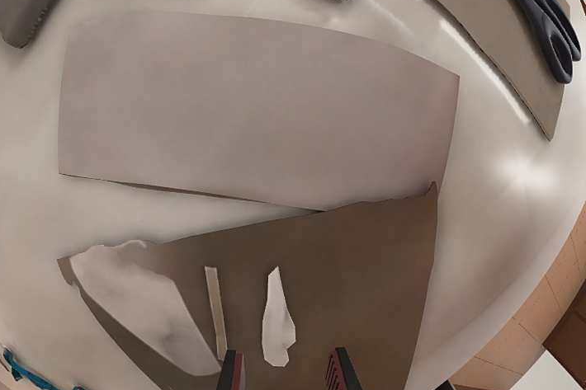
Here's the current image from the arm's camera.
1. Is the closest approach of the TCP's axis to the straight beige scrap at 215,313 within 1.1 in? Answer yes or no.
No.
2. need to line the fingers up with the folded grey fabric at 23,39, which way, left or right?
Left.
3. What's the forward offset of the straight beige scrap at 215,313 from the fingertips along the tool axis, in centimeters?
3.2 cm.
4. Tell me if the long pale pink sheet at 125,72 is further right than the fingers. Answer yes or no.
No.
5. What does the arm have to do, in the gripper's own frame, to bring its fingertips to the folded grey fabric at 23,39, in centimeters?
Left 16.0 cm / up 17.9 cm / forward 2.8 cm.
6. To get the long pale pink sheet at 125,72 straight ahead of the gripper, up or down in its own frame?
Up.
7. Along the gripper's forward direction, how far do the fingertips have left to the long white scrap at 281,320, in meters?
0.032 m.
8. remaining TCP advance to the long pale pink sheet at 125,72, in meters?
0.034 m.
